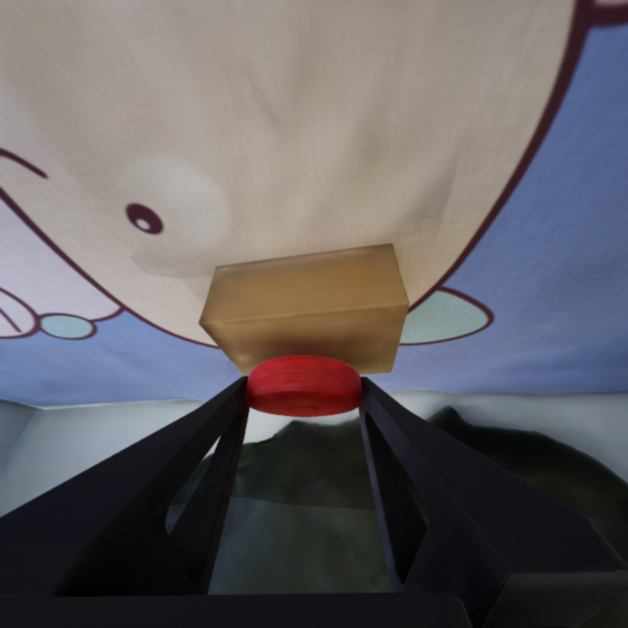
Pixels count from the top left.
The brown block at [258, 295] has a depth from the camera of 10.2 cm.
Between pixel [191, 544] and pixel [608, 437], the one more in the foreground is pixel [191, 544].
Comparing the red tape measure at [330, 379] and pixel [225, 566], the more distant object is pixel [225, 566].
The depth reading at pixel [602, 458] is 18.2 cm.
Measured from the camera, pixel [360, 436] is 19.9 cm away.
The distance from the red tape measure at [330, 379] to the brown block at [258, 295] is 4.6 cm.
